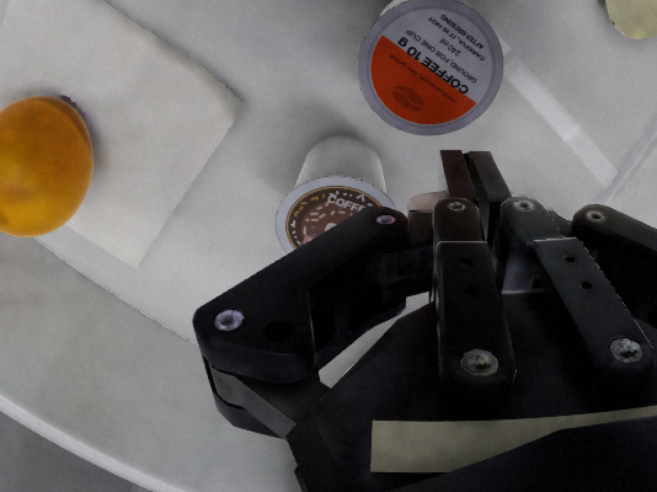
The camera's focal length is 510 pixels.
Can you tell how far the coffee pod at (407, 73) is from the camera, in centimetres? Don't use digits.
Sixteen centimetres
Could you figure out which of the spot at pixel (534, 222) and the orange fruit at (46, 165) is farther away?
The orange fruit at (46, 165)
From the camera's point of view, is the spot at pixel (217, 212) more than 50 centimetres away? True or false?
False
